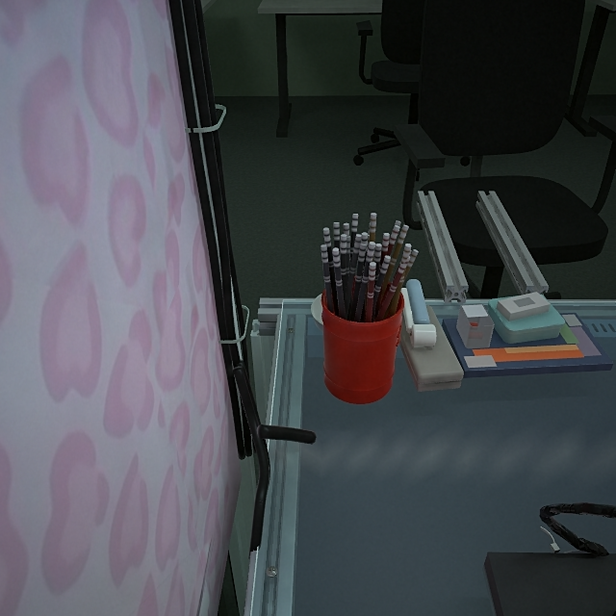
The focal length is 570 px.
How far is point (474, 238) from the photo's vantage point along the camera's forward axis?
1.518 meters

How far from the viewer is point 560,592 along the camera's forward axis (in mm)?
449

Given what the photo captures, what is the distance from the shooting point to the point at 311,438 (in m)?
0.588

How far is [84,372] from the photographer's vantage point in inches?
9.81

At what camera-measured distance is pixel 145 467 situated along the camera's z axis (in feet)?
1.090

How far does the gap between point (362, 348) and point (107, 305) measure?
352mm

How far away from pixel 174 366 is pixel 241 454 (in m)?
0.268

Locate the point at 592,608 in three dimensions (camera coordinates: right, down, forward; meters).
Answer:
(0.220, 0.232, 0.438)

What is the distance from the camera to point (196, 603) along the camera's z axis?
0.457 meters

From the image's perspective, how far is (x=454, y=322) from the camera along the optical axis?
0.739 meters

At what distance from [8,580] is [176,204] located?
26.0 cm

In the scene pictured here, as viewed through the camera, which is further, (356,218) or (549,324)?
(549,324)

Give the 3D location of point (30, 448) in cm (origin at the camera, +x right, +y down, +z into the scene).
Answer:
(-10.0, 5.1, 20.5)

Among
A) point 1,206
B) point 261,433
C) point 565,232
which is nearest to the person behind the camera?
point 1,206

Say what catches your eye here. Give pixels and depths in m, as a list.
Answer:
- red pen cup (346, 342): 0.588 m
- teal container (551, 322): 0.698 m
- pencils (371, 296): 0.550 m

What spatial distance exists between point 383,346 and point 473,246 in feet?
3.205

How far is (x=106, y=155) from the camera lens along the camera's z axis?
0.273m

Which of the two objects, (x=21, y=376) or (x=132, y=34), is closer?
(x=21, y=376)
